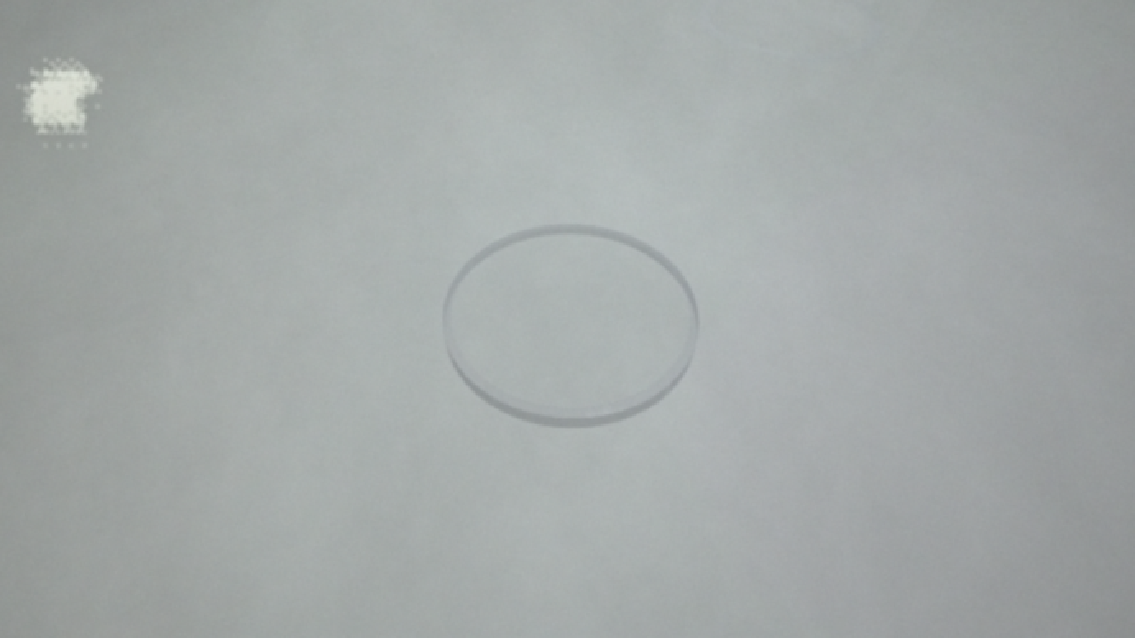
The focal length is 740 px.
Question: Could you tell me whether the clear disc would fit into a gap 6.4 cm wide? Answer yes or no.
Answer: Yes

